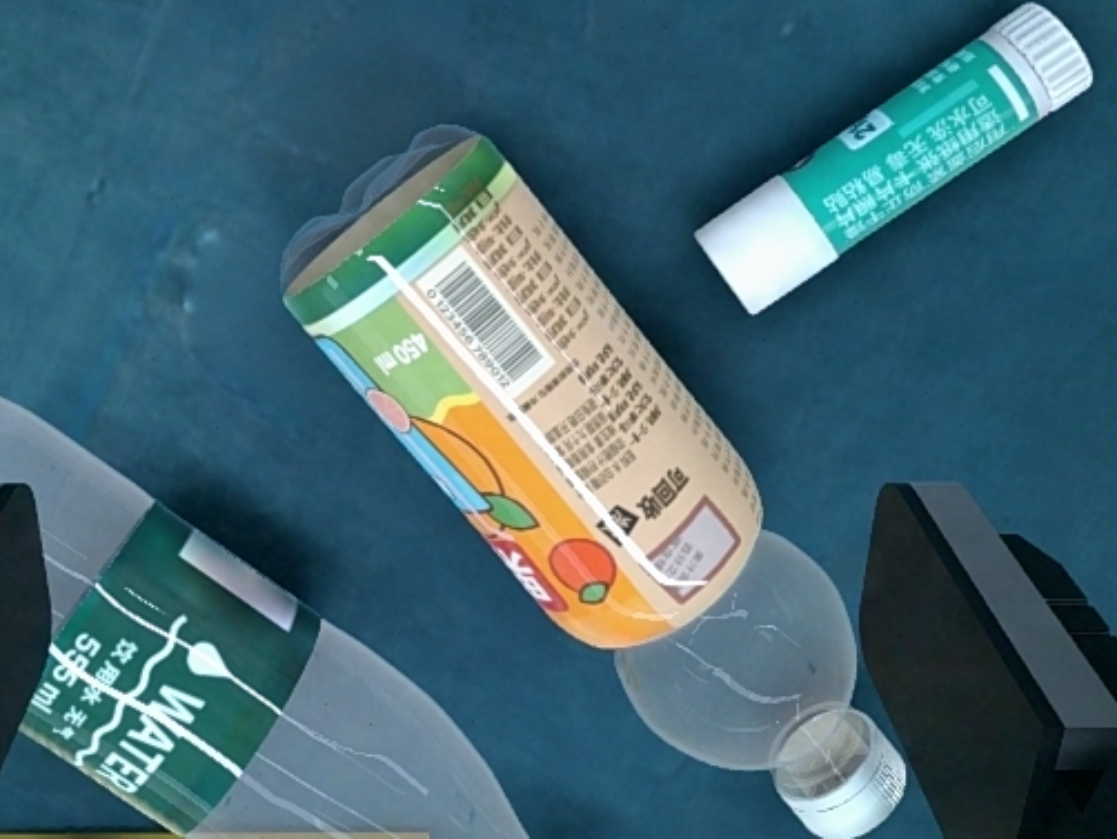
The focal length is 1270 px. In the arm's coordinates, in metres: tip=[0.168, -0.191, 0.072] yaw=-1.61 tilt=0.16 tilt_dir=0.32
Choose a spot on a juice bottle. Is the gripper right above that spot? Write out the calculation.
Juice bottle: at (417, 332)
Going straight down, the gripper lands at: (487, 244)
Gap right in the picture ≈ -0.015 m
Gap up in the picture ≈ -0.019 m
Picture right, in the arm's axes = (cos(yaw), sin(yaw)) = (cos(-1.61), sin(-1.61)) = (-0.039, -0.999)
Picture up, in the arm's axes = (-sin(yaw), cos(yaw)) = (0.999, -0.039)
Move = gap right * picture right + gap up * picture up = -0.015 * (-0.039, -0.999) + (-0.019) * (0.999, -0.039) = (-0.018, 0.016) m
Goal = tip + move = (0.168, -0.191) + (-0.018, 0.016) = (0.150, -0.175) m
Distance to move = sqrt((-0.018)^2 + 0.016^2) = 0.024 m
Lined up (within 0.02 m)? 0.024 >= 0.02, so no
